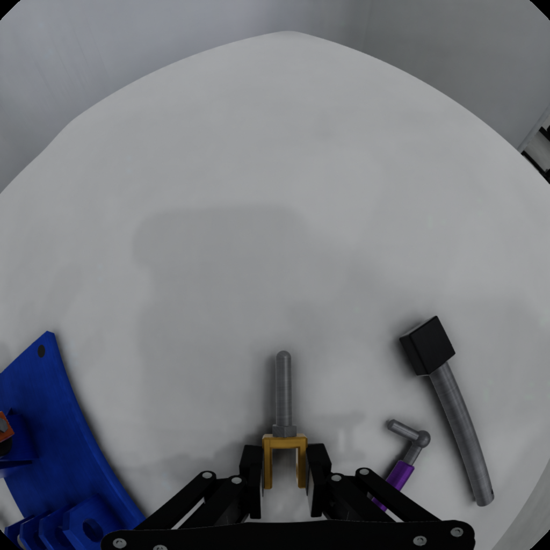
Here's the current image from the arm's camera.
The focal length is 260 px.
### Has the shaft near (430, 339) got more than 6 cm of space between it and the camera?
A: Yes
B: No
A

### Has pixel (109, 259) got more than 6 cm of space between it and the camera?
A: Yes
B: No
A

### Has the forked rod near (283, 361) got more than 20 cm of space between it and the camera?
A: No
B: Yes
A

### Has pixel (384, 336) got more than 20 cm of space between it and the camera?
A: No
B: Yes
A

### Has the link near (422, 442) got more than 5.3 cm of space between it and the camera?
A: No
B: Yes
B

### Has pixel (199, 269) got more than 30 cm of space between it and the camera?
A: No
B: Yes
A

### distance from camera to pixel (245, 161)?
A: 16.9 cm
B: 26.5 cm
A

### How much farther into the scene does pixel (254, 117) lie than pixel (363, 213)?
A: 3.9 cm
B: 7.8 cm
A

